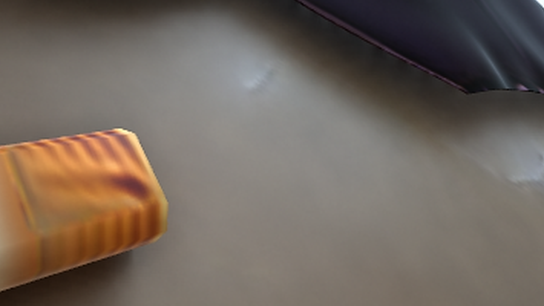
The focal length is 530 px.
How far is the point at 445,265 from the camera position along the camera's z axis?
0.823 feet

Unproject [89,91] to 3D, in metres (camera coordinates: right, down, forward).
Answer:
(-0.066, -0.022, 0.185)

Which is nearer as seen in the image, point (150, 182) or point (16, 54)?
point (150, 182)

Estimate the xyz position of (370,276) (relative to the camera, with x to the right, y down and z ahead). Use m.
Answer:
(0.038, 0.048, 0.218)

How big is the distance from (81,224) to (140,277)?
0.034m

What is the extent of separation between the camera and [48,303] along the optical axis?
0.139 metres

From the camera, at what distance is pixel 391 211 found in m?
0.250

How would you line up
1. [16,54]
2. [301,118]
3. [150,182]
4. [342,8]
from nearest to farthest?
1. [150,182]
2. [16,54]
3. [301,118]
4. [342,8]

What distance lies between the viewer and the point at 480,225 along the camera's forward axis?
287 millimetres

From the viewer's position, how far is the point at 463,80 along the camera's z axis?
12.42 inches

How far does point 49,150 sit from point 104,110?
0.161 feet

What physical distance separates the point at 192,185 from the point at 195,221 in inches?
0.55

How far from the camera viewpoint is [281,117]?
0.242 meters

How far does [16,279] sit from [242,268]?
0.260 feet

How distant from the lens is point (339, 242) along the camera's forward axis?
0.219 meters

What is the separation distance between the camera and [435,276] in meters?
0.243

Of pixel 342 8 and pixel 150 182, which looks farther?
pixel 342 8

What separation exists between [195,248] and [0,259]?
0.069 meters

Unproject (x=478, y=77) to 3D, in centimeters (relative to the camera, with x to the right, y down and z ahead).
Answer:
(12.1, -4.5, 32.6)

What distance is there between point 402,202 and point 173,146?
11.8 cm

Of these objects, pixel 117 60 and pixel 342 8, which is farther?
pixel 342 8

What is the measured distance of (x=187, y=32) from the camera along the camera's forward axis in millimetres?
236

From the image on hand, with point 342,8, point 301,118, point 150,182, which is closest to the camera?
point 150,182
